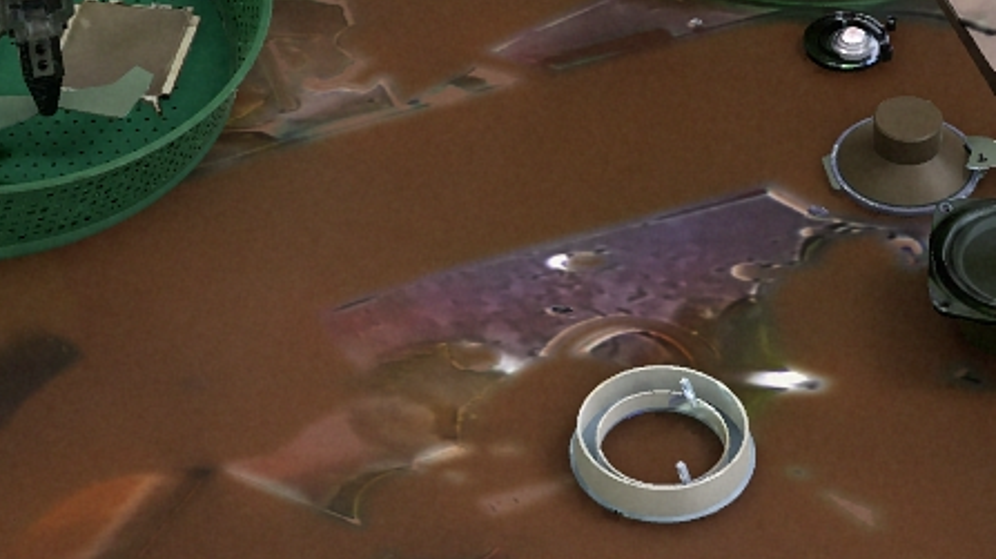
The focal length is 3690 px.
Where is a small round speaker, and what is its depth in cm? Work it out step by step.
Location: (923, 148)
Edges: (878, 213), (940, 110)
Size in the image = √((940 − 878)² + (213 − 110)²) = 120 px
Physical size ≈ 5.8 cm
Distance = focal length × physical size ÷ size in the image = 3690 × 5.8 ÷ 120 = 178.3 cm
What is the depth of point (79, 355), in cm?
173.3
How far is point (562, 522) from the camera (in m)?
1.636
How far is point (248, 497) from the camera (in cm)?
165.8
